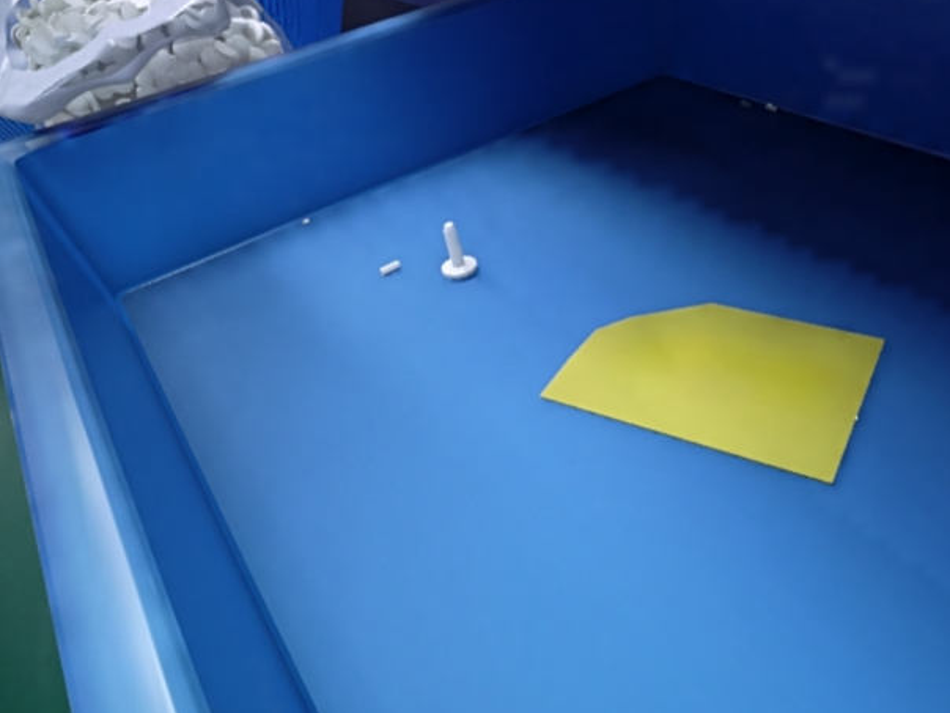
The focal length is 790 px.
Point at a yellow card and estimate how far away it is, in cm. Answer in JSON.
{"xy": [777, 389], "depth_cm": 25.5}
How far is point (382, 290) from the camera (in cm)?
34.0
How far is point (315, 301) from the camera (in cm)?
34.0
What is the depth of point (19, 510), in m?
0.275
